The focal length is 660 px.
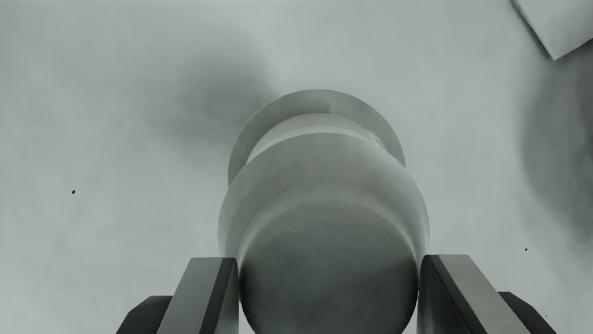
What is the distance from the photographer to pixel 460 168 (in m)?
0.224

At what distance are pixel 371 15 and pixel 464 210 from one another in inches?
2.91

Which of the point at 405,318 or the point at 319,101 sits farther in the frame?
the point at 319,101

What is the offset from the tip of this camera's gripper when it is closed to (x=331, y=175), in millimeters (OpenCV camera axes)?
(1, -20, 2)

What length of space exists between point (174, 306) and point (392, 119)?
0.493 feet

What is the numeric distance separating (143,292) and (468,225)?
4.61 inches

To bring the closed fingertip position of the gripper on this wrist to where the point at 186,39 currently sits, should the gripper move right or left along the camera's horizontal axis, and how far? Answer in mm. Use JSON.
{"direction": "left", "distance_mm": 40}

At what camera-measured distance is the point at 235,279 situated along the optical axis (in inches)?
3.88

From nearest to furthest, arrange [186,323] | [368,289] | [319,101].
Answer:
[186,323]
[368,289]
[319,101]

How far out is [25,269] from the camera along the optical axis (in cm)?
23.2

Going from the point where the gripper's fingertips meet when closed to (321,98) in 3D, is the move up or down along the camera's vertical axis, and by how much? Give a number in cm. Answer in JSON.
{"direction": "up", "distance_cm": 3.8}

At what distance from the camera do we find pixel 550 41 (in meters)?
0.210

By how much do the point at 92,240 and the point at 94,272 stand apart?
0.012 m

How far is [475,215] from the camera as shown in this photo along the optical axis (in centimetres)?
22.8

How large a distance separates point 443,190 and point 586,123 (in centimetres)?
5.2

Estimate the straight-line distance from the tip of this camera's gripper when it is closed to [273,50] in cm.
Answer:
12.6

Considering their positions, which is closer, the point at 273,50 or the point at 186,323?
the point at 186,323

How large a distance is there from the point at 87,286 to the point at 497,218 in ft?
0.480

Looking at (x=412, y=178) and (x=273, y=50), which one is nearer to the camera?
(x=412, y=178)

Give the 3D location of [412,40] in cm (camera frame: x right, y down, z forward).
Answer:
(3.8, -4.1, 21.4)

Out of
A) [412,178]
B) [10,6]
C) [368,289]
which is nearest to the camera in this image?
[368,289]

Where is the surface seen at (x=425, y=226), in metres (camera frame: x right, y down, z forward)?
(0.023, 0.011, 0.117)

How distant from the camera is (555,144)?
22.2cm

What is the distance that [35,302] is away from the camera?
235mm

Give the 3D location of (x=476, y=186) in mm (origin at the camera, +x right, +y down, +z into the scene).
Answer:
(62, 7, 226)

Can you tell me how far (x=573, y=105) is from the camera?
0.219 metres

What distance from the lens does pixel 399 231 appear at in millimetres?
100
